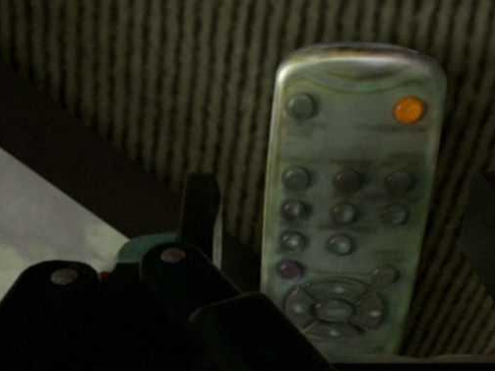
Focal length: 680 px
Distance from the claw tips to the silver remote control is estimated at 2.6 cm.
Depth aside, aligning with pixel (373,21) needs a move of 1.3 cm to the right and 3.6 cm up.
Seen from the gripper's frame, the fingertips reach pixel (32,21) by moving 8.4 cm to the left, 3.4 cm up and 4.9 cm forward.
